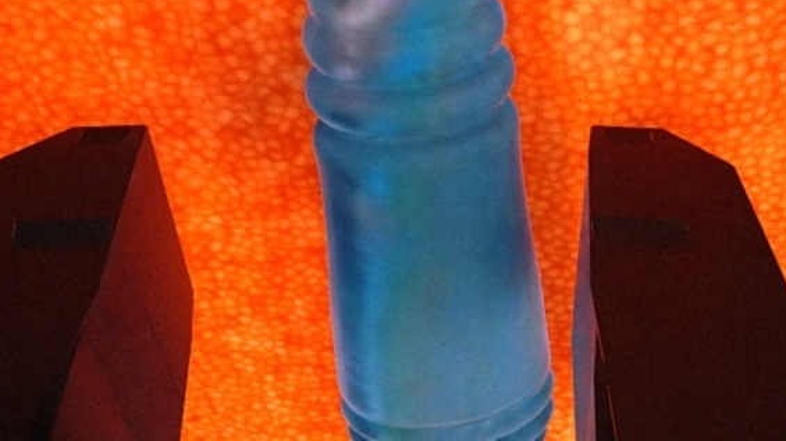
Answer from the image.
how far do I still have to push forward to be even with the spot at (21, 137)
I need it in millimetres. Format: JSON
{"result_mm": 14}
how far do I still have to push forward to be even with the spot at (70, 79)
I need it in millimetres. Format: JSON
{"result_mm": 15}
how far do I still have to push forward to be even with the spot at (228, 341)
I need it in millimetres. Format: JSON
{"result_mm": 14}
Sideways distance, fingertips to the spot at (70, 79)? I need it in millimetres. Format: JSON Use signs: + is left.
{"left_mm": 28}
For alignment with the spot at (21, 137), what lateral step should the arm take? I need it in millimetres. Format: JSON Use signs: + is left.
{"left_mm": 35}
